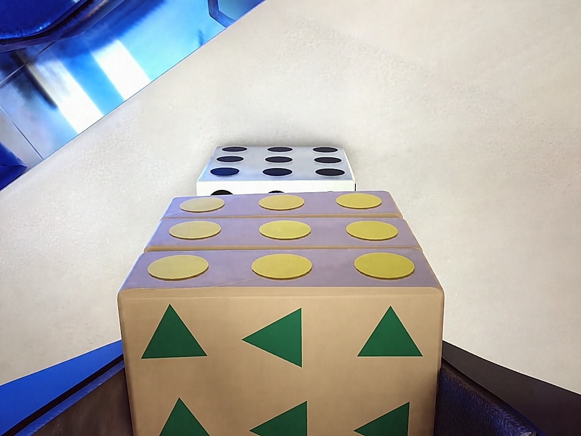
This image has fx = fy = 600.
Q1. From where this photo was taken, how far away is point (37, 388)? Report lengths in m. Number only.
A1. 0.095

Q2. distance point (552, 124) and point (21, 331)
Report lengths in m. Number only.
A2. 0.271

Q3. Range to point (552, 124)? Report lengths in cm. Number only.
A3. 26.4

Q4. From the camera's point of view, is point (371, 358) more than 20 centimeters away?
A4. No.

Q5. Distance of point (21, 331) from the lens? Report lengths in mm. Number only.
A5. 300

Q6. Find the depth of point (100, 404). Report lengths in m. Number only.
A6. 0.100

